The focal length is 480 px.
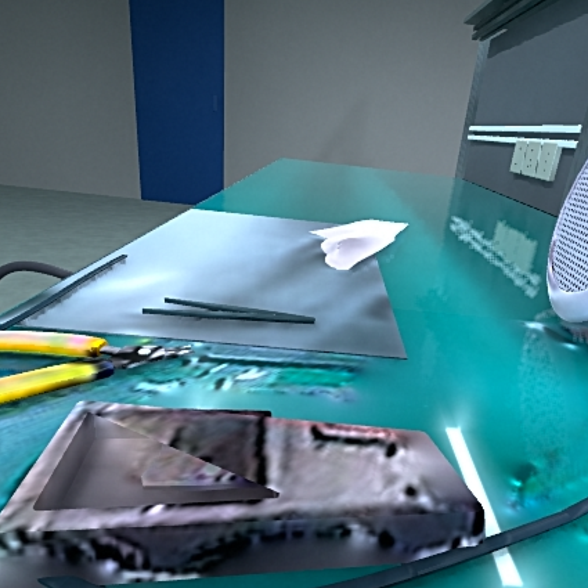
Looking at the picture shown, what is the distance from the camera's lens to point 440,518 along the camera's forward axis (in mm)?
149

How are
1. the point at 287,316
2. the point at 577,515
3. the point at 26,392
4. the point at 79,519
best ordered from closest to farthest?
the point at 79,519
the point at 577,515
the point at 26,392
the point at 287,316

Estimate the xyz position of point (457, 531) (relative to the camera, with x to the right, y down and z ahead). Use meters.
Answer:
(0.055, 0.081, 0.150)

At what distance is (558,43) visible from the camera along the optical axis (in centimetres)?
116.0

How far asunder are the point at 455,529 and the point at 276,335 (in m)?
0.187

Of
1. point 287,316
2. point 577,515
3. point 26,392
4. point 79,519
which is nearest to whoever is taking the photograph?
point 79,519

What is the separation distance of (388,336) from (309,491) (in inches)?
7.20

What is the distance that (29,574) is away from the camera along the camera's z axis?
0.140 meters

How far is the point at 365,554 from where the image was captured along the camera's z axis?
14.8 centimetres

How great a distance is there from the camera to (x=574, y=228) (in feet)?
1.348

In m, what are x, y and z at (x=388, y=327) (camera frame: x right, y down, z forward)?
(0.070, 0.026, 0.344)

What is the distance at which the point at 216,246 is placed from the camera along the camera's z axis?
52.9 centimetres

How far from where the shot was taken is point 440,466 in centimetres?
17.3

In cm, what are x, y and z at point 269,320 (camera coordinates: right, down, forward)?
(-1.6, 2.1, 33.6)

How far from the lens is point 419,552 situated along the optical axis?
15.0 cm

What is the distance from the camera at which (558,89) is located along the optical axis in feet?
3.705

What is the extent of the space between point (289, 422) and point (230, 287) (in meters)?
0.223

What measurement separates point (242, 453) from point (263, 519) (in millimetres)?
34

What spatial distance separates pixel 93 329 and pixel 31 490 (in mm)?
164

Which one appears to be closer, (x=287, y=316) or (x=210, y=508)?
(x=210, y=508)

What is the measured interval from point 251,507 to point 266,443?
3.4 cm

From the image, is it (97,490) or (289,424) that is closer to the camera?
(97,490)

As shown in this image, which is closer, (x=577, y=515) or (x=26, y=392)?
(x=577, y=515)
